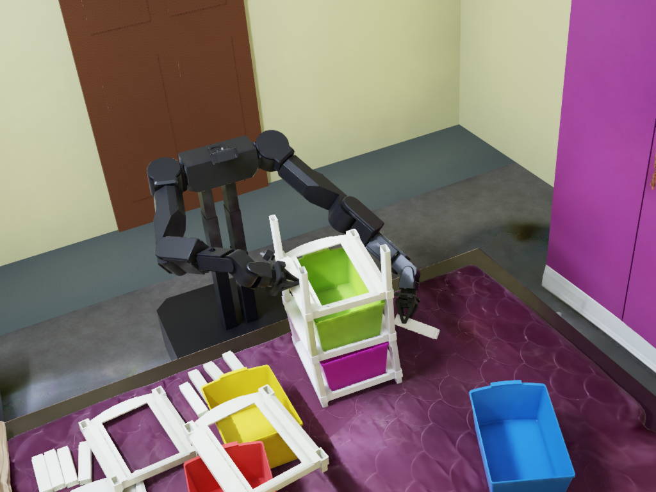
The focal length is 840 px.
1. Depth of the white plastic leg at pixel <426, 330> from the viewer? Tell me briefly.
Maybe 2.90 meters.
2. Please tell me the depth of the blue bin at pixel <504, 408> as seen from the camera. Tell me briefly.
Estimated at 2.60 meters.
3. Give the depth of pixel <409, 329> relative to the camera. Tell me briefly.
About 2.92 meters.
4. Can you tell me whether pixel <376, 251> or pixel <488, 462> is closer to the camera? Tell me briefly.
Going with pixel <488, 462>.
5. Tell me the distance from the camera to pixel <501, 409>. Tell me briefly.
Depth: 2.60 meters.
6. How far back from the lens is pixel <236, 387>? Tell me briefly.
That's 2.75 meters.
